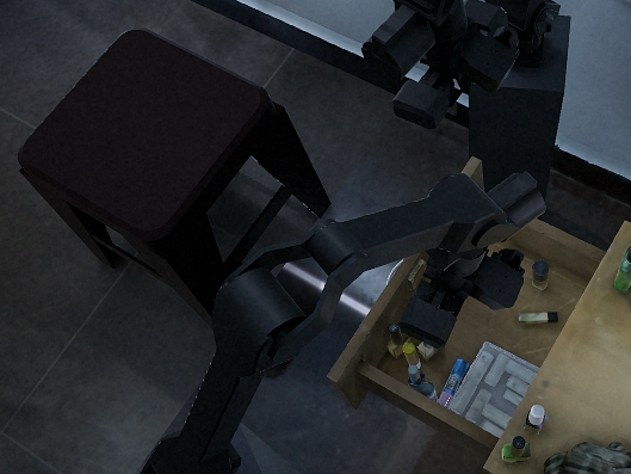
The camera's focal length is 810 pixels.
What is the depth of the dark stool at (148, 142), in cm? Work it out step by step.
Real size ~ 43.6 cm
Edges: (80, 78), (255, 243)
Size in pixels = sqrt((255 - 80)**2 + (243 - 78)**2) = 241 px
Depth = focal length * real size / size in pixels = 810 * 43.6 / 241 = 146.5 cm
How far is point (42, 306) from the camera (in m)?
1.79
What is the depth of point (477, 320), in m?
1.17
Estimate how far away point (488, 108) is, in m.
1.24
